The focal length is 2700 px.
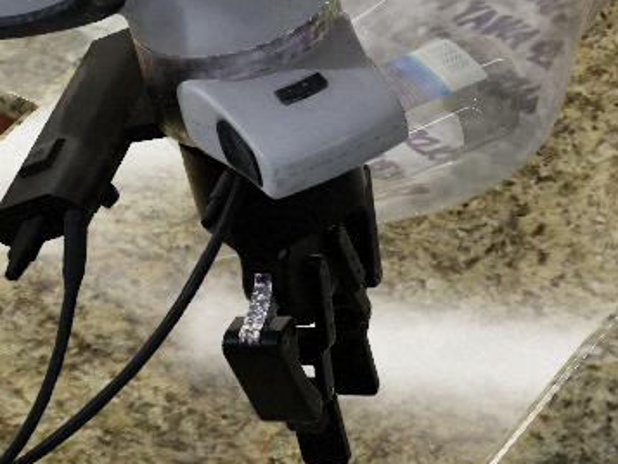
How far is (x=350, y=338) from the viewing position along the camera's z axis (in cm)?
124.1

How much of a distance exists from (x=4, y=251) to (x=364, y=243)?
0.480 metres

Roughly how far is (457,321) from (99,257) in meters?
0.227

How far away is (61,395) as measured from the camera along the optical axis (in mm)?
1576

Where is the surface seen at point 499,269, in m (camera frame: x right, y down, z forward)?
(0.116, 0.023, 1.654)

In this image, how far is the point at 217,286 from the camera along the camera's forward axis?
1.645 meters

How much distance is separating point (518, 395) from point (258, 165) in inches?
21.09

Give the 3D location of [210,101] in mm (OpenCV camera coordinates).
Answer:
(-40, -53, 1086)

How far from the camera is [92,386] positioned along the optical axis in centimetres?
158.1

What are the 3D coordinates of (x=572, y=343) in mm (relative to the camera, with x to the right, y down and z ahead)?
(156, 66, 1604)

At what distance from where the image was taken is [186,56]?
108.9cm

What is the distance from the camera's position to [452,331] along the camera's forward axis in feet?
5.292

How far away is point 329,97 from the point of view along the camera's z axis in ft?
3.542

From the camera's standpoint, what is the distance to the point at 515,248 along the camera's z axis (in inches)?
65.66

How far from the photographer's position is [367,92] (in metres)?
1.081
